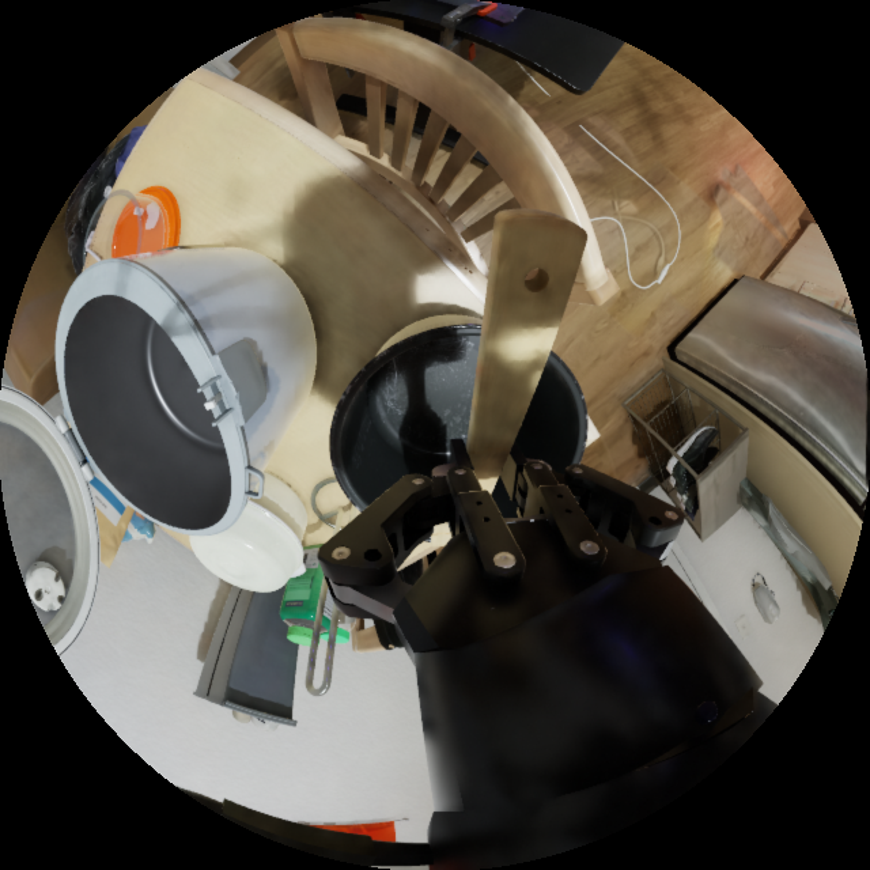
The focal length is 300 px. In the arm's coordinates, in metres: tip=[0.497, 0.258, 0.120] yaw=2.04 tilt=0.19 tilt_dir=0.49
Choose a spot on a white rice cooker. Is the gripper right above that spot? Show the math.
White rice cooker: pixel (186, 373)
Where the gripper would land: (445, 349)
Offset right in the picture ≈ -0.315 m
Offset up in the picture ≈ 0.023 m (measured in the arm's xy plane; from this camera angle, the point appears below the landing spot)
Picture right, in the arm's axes = (cos(yaw), sin(yaw)) = (cos(2.04), sin(2.04)) = (-0.452, 0.892)
Picture up, in the arm's axes = (-sin(yaw), cos(yaw)) = (-0.892, -0.452)
Move = offset right × picture right + offset up × picture up = -0.315 × (-0.452, 0.892) + 0.023 × (-0.892, -0.452) = (0.122, -0.291) m
Goal = tip + move = (0.497, 0.258) + (0.122, -0.291) = (0.619, -0.033) m
Length of the move = √(0.122² + (-0.291)²) = 0.316 m
Lined up (within 0.02 m)? 0.316 ≥ 0.02, so no
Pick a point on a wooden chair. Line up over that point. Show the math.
Wooden chair: pixel (538, 167)
Where the gripper would land: (445, 349)
Offset right in the picture ≈ 0.069 m
Offset up in the picture ≈ 0.196 m
Picture right, in the arm's axes = (cos(yaw), sin(yaw)) = (cos(2.04), sin(2.04)) = (-0.452, 0.892)
Picture up, in the arm's axes = (-sin(yaw), cos(yaw)) = (-0.892, -0.452)
Move = offset right × picture right + offset up × picture up = 0.069 × (-0.452, 0.892) + 0.196 × (-0.892, -0.452) = (-0.206, -0.027) m
Goal = tip + move = (0.497, 0.258) + (-0.206, -0.027) = (0.291, 0.231) m
Length of the move = √((-0.206)² + (-0.027)²) = 0.208 m
Lined up before the move (within 0.02 m)? 0.208 ≥ 0.02, so no
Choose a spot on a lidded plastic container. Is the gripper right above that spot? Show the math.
Lidded plastic container: pixel (287, 500)
Where the gripper would land: (445, 349)
Offset right in the picture ≈ -0.252 m
Offset up in the picture ≈ -0.216 m
Picture right, in the arm's axes = (cos(yaw), sin(yaw)) = (cos(2.04), sin(2.04)) = (-0.452, 0.892)
Picture up, in the arm's axes = (-sin(yaw), cos(yaw)) = (-0.892, -0.452)
Move = offset right × picture right + offset up × picture up = -0.252 × (-0.452, 0.892) + (-0.216) × (-0.892, -0.452) = (0.307, -0.127) m
Goal = tip + move = (0.497, 0.258) + (0.307, -0.127) = (0.804, 0.131) m
Length of the move = √(0.307² + (-0.127)²) = 0.332 m
Lined up (within 0.02 m)? 0.332 ≥ 0.02, so no
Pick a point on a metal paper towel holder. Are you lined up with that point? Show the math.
Metal paper towel holder: pixel (318, 615)
Where the gripper would land: (445, 349)
Offset right in the picture ≈ -0.176 m
Offset up in the picture ≈ -0.258 m
Picture right, in the arm's axes = (cos(yaw), sin(yaw)) = (cos(2.04), sin(2.04)) = (-0.452, 0.892)
Picture up, in the arm's axes = (-sin(yaw), cos(yaw)) = (-0.892, -0.452)
Move = offset right × picture right + offset up × picture up = -0.176 × (-0.452, 0.892) + (-0.258) × (-0.892, -0.452) = (0.310, -0.040) m
Goal = tip + move = (0.497, 0.258) + (0.310, -0.040) = (0.807, 0.218) m
Length of the move = √(0.310² + (-0.040)²) = 0.313 m
Lined up (within 0.02 m)? 0.313 ≥ 0.02, so no
